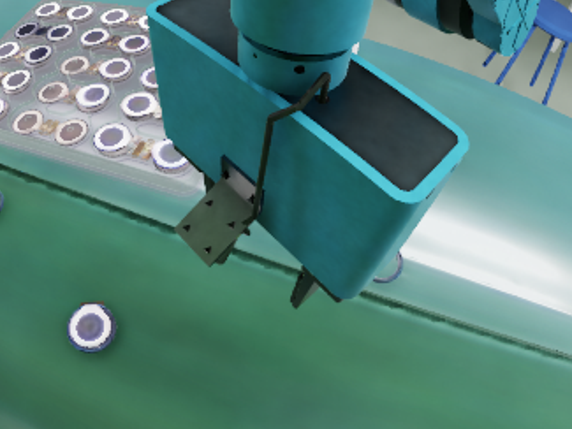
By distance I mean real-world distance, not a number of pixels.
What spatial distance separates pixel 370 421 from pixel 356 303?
0.381 feet

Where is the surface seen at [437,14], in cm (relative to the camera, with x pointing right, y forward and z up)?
(12.3, 30.9, 15.5)

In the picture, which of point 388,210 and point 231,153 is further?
point 231,153

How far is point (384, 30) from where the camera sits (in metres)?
1.957

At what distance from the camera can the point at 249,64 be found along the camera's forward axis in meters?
0.147

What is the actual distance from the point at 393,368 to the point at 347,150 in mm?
314

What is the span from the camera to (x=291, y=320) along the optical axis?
16.03 inches

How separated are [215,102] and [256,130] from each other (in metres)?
0.024

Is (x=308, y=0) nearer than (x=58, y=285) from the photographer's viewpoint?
Yes

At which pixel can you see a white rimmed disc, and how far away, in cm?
[90, 326], 37.2 cm

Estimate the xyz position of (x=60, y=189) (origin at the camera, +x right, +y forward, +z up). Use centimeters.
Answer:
(-25.6, 45.4, 3.0)

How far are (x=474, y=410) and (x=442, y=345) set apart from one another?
0.075 m

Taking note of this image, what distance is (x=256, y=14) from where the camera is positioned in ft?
0.405

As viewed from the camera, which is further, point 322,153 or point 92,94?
point 92,94

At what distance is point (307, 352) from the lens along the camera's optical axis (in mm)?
393

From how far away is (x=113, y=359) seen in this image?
0.365m

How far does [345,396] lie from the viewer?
1.227ft

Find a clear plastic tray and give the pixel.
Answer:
(55, 118)

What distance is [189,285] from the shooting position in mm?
414
